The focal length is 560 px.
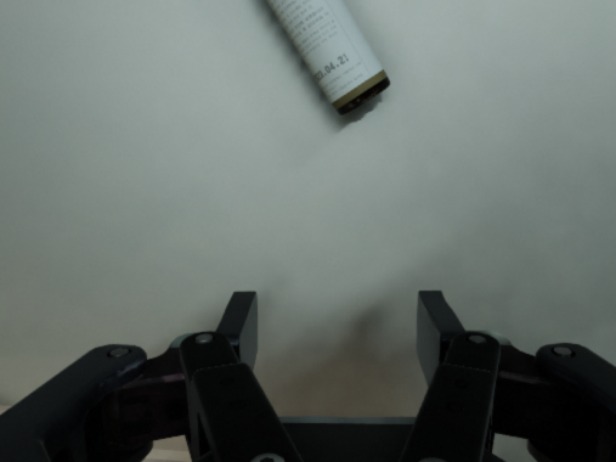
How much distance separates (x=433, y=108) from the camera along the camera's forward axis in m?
0.230

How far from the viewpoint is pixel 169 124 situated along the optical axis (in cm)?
23.7

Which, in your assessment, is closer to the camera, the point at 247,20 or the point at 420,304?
the point at 420,304

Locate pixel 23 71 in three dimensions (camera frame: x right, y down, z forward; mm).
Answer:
(-115, -65, 235)

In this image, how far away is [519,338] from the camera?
0.820 ft

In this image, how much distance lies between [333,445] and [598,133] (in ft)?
0.623

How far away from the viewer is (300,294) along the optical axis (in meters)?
0.250

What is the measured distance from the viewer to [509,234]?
0.787 ft

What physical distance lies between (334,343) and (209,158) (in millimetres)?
98

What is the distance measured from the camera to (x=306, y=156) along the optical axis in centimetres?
23.7

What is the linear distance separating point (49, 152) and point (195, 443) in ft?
0.545

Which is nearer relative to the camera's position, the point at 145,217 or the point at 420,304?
the point at 420,304

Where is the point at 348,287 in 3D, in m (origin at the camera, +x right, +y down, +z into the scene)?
(0.018, 0.025, 0.249)

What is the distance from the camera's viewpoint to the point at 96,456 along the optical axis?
0.433 ft

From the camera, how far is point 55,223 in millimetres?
248

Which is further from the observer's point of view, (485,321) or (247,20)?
(485,321)

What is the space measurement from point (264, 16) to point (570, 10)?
0.399ft

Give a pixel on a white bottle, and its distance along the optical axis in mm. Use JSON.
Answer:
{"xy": [311, 16], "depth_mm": 202}
